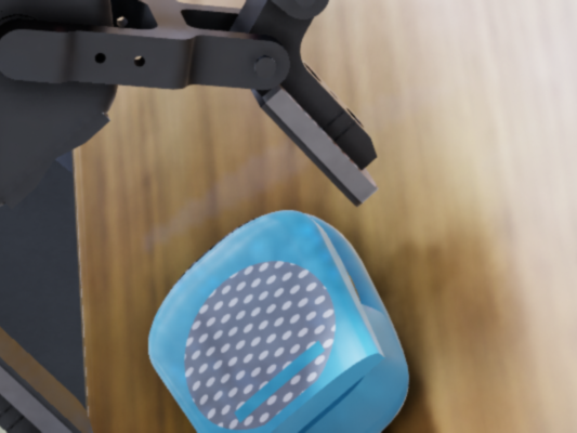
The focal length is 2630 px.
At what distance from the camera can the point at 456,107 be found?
2.176 ft

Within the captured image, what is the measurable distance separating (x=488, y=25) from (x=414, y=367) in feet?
0.311

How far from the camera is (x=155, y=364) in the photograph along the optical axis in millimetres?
652

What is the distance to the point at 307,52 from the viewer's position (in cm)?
69.8

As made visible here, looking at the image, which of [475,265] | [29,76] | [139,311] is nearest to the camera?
[29,76]

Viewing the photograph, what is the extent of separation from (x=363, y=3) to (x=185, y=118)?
58 mm

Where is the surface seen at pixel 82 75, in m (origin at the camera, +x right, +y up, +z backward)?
(-0.046, 0.032, -0.593)

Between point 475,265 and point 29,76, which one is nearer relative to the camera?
point 29,76

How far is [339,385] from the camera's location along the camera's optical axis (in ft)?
1.999

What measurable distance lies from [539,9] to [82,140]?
0.130 m

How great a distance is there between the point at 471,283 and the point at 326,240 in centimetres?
3.7

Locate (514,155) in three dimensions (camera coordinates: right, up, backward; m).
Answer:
(0.056, 0.015, -0.647)

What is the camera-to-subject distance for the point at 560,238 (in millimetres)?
629

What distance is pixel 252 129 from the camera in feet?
2.281

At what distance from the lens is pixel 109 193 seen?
0.711 m

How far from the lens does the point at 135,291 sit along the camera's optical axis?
2.265 ft

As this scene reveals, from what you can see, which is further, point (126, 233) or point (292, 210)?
point (126, 233)

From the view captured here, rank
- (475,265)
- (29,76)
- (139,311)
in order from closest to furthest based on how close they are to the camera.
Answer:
(29,76) < (475,265) < (139,311)

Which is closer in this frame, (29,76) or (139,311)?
(29,76)

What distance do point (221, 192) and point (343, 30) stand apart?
2.11 inches

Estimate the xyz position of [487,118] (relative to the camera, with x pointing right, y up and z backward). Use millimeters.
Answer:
(50, 24, -657)

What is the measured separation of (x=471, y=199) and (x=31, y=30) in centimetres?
12.6

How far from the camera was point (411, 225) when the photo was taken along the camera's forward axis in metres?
0.654
